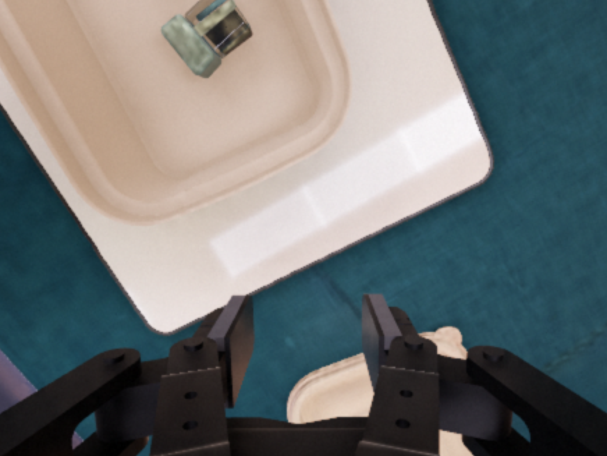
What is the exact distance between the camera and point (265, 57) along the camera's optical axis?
0.696ft

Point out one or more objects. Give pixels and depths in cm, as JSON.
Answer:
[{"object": "small pencil sharpener", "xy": [190, 36], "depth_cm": 18.8}]

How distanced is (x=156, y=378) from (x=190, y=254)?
0.460ft

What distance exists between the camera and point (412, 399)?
7.7cm

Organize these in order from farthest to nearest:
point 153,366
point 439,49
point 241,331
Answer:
point 439,49
point 241,331
point 153,366

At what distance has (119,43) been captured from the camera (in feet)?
0.695

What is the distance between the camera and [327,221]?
233 mm

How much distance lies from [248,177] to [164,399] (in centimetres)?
11.3

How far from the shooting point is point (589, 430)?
0.246ft

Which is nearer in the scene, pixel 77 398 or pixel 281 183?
pixel 77 398

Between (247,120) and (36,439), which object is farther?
(247,120)

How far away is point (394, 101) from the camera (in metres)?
0.217

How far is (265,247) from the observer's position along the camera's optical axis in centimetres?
23.8

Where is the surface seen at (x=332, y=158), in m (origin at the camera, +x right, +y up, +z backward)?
(0.016, 0.038, -0.225)

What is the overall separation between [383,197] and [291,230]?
0.180 feet

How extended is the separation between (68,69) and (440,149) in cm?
18.4

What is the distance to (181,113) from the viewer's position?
0.721ft

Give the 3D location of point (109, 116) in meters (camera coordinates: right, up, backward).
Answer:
(-0.093, 0.054, -0.201)
